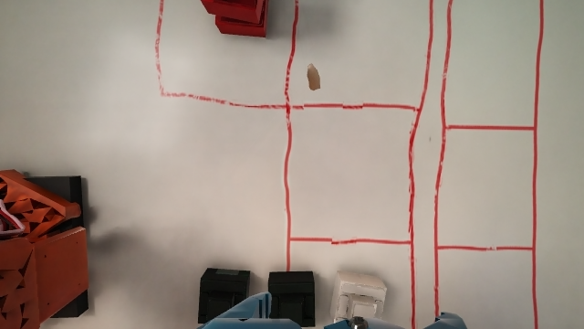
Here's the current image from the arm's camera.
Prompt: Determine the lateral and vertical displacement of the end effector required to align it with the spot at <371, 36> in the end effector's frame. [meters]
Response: right by 0.053 and up by 0.152

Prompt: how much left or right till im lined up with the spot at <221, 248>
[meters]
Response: left by 0.056

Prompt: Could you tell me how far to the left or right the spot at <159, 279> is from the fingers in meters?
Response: left by 0.102

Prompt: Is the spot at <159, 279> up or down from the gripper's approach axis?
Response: down

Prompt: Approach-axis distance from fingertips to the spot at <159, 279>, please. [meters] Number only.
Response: 0.083

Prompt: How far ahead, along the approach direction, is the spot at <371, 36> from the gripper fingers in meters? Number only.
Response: 0.079

